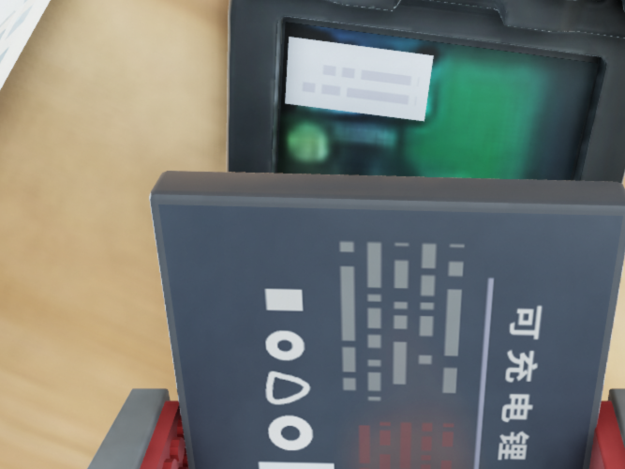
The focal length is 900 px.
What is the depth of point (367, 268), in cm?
10.0
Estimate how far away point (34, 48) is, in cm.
16.4
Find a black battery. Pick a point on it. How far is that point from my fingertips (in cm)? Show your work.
Where the fingertips would meet: pixel (390, 452), depth ≈ 12.4 cm
Black battery: pixel (304, 341), depth ≈ 10.5 cm
Ahead = object depth − fingertip depth = 10.5 − 12.4 = -1.9 cm
Right of the fingertips ≈ -1.0 cm
Down from the fingertips ≈ -1.7 cm
Distance = √(ahead² + right² + down²) = √((-1.9)² + (-1.0)² + (-1.7)²) = 2.7 cm
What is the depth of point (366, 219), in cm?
9.7
